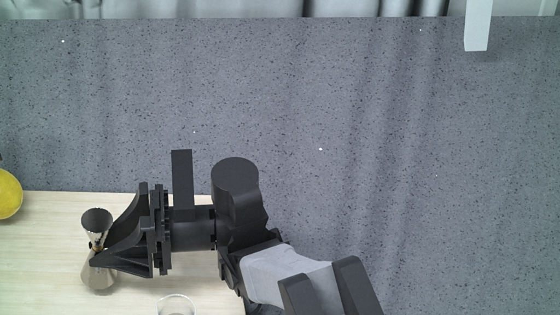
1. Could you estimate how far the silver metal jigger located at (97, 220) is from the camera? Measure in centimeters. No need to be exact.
Approx. 202 centimetres
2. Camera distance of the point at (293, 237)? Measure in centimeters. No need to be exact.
Approx. 219 centimetres
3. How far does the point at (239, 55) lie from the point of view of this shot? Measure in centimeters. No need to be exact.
Approx. 238 centimetres
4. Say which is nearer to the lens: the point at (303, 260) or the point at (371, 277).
The point at (303, 260)
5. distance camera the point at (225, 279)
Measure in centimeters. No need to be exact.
Approx. 198 centimetres
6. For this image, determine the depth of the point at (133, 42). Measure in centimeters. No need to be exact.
Approx. 238 centimetres
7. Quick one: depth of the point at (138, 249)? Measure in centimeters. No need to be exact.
Approx. 202 centimetres
